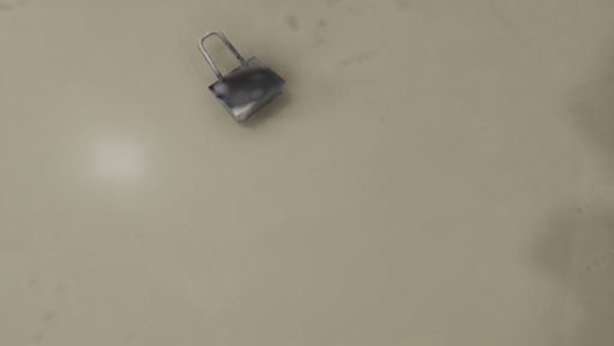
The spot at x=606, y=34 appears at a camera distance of 0.115 m.
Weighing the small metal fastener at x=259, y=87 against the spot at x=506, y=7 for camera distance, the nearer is the small metal fastener at x=259, y=87.
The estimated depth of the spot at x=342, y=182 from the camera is 0.089 m.
